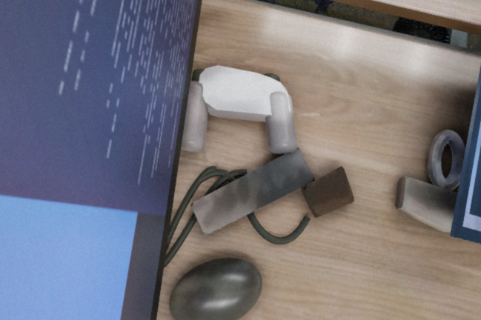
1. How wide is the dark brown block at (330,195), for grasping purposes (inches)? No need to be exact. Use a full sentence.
A grasp on the dark brown block at (330,195) requires a jaw opening of about 2in.
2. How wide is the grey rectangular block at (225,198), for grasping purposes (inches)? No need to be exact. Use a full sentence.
A grasp on the grey rectangular block at (225,198) requires a jaw opening of about 2in.
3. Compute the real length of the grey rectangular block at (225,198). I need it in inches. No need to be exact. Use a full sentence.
In real life, the grey rectangular block at (225,198) is about 6in long.
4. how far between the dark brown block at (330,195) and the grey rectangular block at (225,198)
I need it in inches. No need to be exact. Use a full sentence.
The segment joining the dark brown block at (330,195) and the grey rectangular block at (225,198) has a length of 5in.
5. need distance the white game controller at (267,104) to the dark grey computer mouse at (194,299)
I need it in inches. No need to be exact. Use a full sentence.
The real-world distance between the white game controller at (267,104) and the dark grey computer mouse at (194,299) is approximately 10in.
